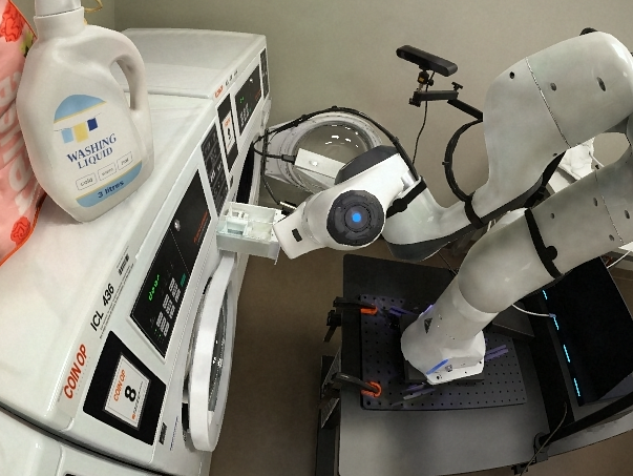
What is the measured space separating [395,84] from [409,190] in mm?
1202

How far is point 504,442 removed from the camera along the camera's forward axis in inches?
24.20

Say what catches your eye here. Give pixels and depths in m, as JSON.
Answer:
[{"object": "white laundry detergent jug", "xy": [75, 132], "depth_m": 0.300}]

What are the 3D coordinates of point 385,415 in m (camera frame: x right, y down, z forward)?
(0.149, 0.383, 0.648)

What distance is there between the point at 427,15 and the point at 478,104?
526mm

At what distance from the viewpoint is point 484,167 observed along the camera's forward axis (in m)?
1.73

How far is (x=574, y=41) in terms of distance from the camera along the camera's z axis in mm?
218

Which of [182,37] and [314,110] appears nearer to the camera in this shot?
[182,37]

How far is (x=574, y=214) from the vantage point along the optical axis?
344 millimetres

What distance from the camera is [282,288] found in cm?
175.7

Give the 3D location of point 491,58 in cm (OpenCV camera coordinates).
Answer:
(82.9, -84.0, 128.0)

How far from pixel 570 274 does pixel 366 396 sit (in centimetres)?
63.0

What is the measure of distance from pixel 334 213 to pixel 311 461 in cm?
121.8

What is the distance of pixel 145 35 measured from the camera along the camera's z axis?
1042mm

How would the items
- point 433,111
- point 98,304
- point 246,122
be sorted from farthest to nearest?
1. point 433,111
2. point 246,122
3. point 98,304

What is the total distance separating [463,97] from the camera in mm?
1441

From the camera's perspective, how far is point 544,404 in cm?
68.9

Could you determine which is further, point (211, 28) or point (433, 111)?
point (433, 111)
